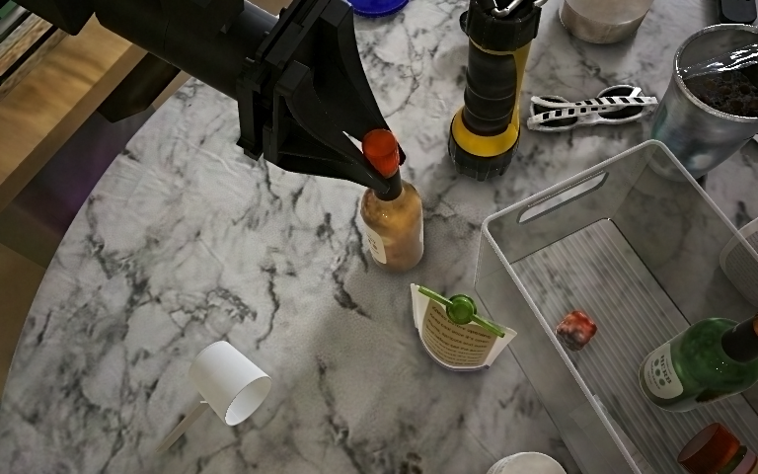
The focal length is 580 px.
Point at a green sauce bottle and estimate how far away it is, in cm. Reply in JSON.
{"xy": [715, 369], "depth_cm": 36.8}
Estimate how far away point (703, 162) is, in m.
0.501
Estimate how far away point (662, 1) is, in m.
0.640
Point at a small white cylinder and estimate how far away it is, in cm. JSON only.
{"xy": [236, 390], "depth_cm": 45.0}
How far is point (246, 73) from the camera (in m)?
0.308
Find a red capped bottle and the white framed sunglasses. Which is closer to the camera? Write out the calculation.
Red capped bottle: at (403, 208), depth ≈ 43.7 cm
White framed sunglasses: at (548, 118), depth ≈ 56.5 cm
Comparison: 43.7 < 56.5
Answer: red capped bottle
